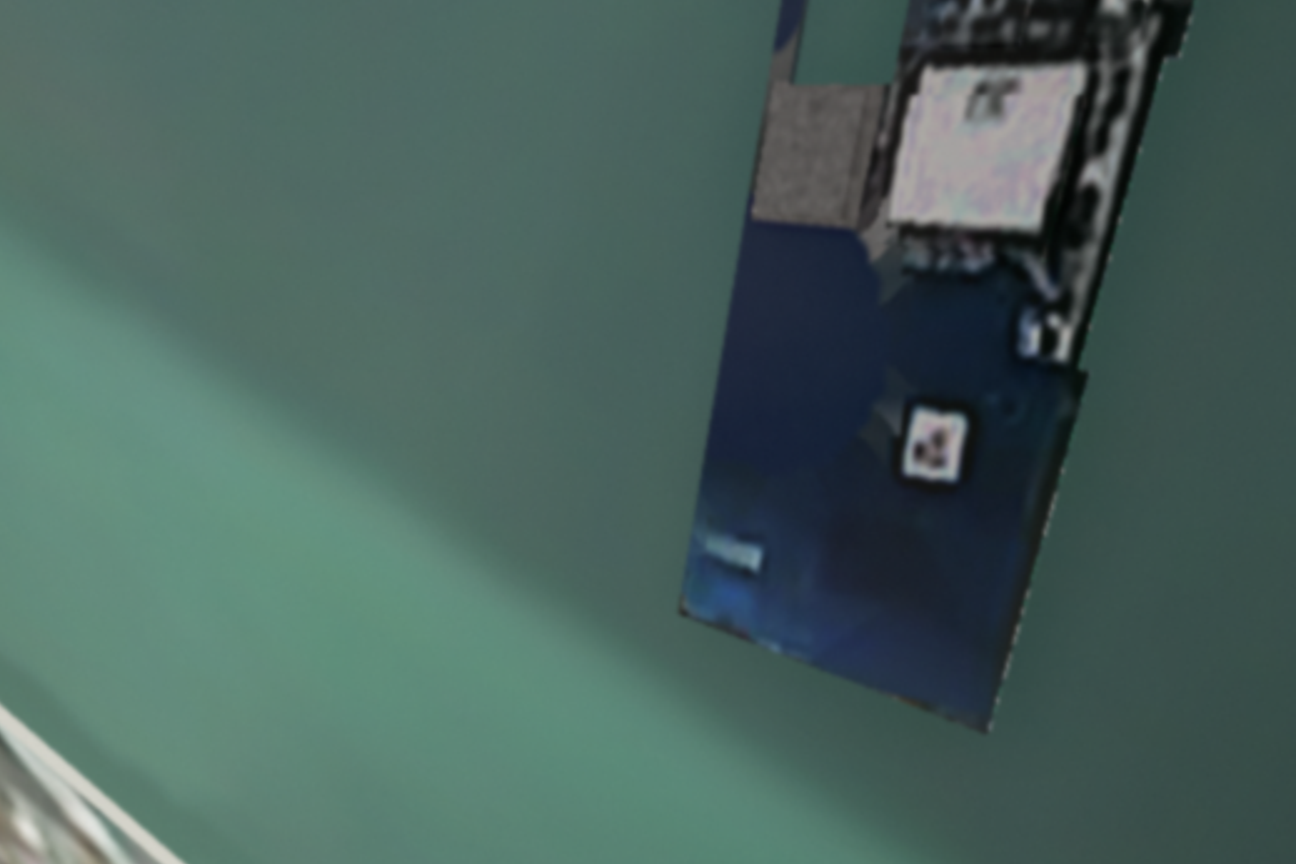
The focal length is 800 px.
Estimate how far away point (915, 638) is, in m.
0.084
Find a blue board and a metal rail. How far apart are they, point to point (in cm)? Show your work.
Blue board: at (922, 275), depth ≈ 7.9 cm
Metal rail: at (21, 850), depth ≈ 15.4 cm
Difference across the image ≈ 17.2 cm
Depth difference = 15.4 - 7.9 = 7.5 cm
Distance = √(difference across the image² + depth difference²) = √(17.2² + 7.5²) = 18.8 cm
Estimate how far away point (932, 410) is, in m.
0.080
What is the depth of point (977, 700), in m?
0.081
